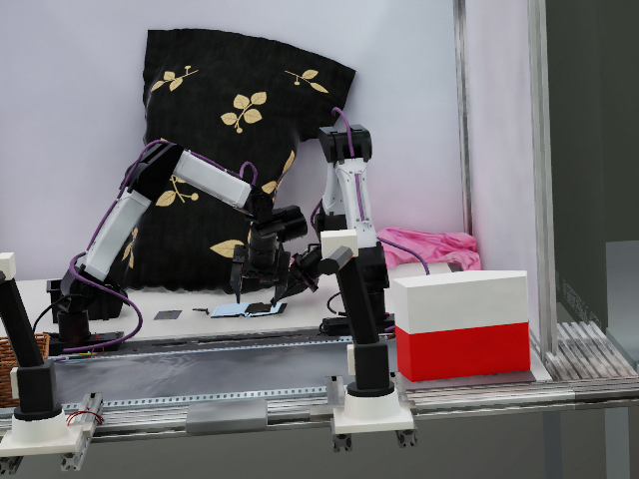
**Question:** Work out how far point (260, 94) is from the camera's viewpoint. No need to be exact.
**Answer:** approx. 13 feet

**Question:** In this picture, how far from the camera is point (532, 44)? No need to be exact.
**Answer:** approx. 10 feet

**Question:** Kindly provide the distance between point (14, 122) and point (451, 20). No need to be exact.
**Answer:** approx. 4 feet

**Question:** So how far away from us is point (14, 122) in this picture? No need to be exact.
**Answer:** approx. 13 feet

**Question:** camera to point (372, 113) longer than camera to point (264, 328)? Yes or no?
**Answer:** yes

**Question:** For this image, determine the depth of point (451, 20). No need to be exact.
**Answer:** approx. 13 feet

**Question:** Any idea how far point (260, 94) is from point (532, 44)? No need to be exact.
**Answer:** approx. 4 feet

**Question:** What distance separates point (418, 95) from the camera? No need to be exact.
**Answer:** approx. 13 feet

